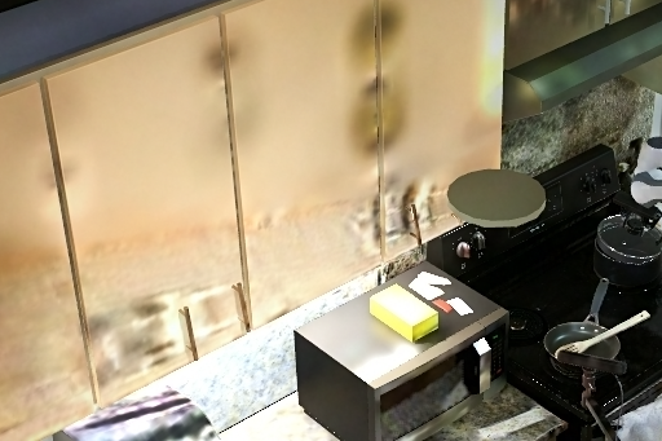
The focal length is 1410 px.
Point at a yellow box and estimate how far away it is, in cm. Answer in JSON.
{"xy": [409, 316], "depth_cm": 372.7}
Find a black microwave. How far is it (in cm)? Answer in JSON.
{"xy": [389, 404], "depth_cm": 363.1}
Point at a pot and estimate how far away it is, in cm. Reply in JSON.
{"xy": [653, 268], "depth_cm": 424.4}
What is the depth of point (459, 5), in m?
3.319
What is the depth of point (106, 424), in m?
3.405
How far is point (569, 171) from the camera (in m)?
4.312
